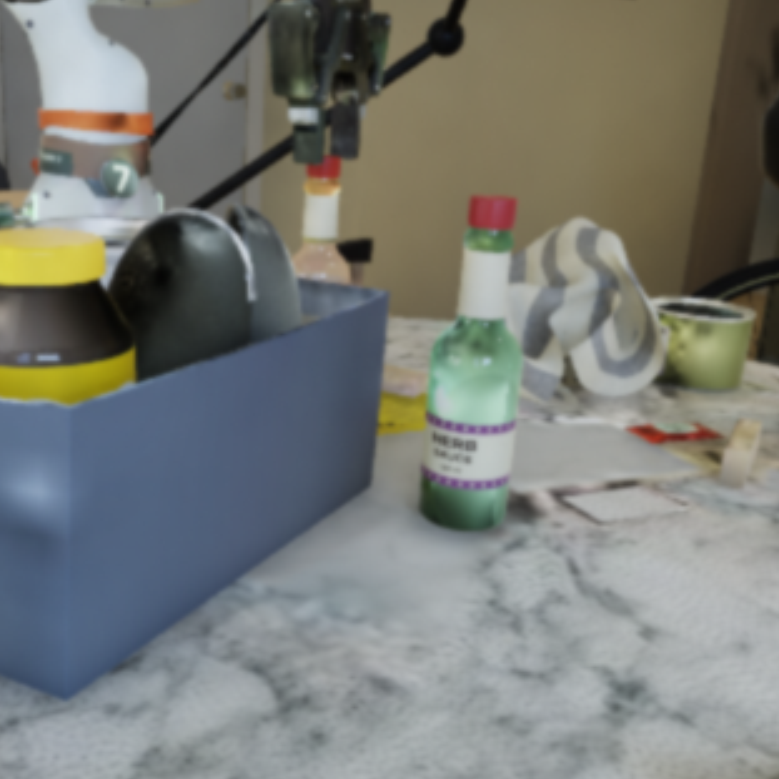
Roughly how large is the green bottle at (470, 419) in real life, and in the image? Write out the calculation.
Real span ≈ 15.8 cm
Edges: (458, 530), (491, 231)
Span in pixels = √((491 − 458)² + (530 − 231)²) = 301 px
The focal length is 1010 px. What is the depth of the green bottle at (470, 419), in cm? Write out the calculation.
Distance = focal length × real span / span in pixels = 1010 × 15.8 / 301 = 53.0 cm
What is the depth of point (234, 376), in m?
0.430
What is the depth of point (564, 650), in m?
0.434
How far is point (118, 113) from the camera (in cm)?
104.5
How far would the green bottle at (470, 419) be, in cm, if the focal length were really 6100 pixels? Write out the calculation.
Distance = focal length × real span / span in pixels = 6100 × 15.8 / 301 = 320.2 cm
